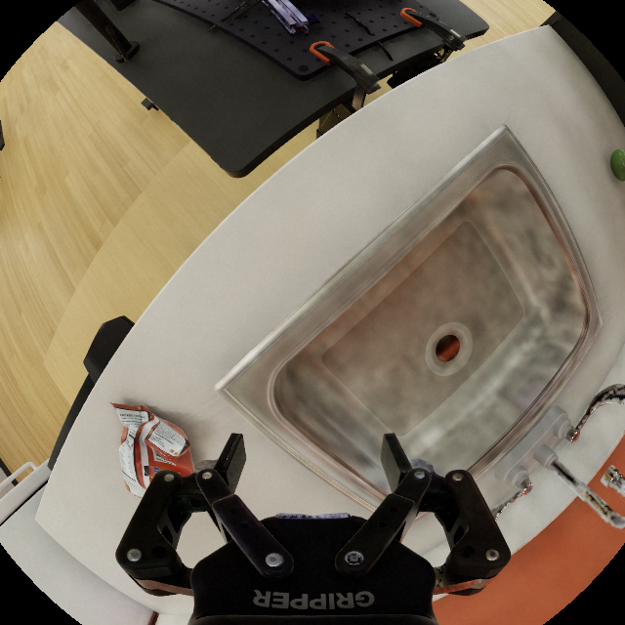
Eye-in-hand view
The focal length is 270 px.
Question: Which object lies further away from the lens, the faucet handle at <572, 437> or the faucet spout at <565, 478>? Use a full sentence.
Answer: Measured from the camera, the farther of the faucet handle at <572, 437> and the faucet spout at <565, 478> is the faucet handle.

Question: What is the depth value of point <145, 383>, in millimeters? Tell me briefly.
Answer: The image puts point <145, 383> at a depth of 265 mm.

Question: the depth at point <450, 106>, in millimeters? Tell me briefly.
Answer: The depth of point <450, 106> is 220 mm.

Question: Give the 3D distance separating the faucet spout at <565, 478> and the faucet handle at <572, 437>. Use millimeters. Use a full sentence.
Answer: The actual distance between the faucet spout at <565, 478> and the faucet handle at <572, 437> is close to 61 mm.

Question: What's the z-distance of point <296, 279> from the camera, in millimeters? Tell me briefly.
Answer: Point <296, 279> lies at roughly 250 mm from the camera.

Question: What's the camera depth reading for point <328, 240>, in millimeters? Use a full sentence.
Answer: From the look of it, point <328, 240> is 245 mm from the camera.

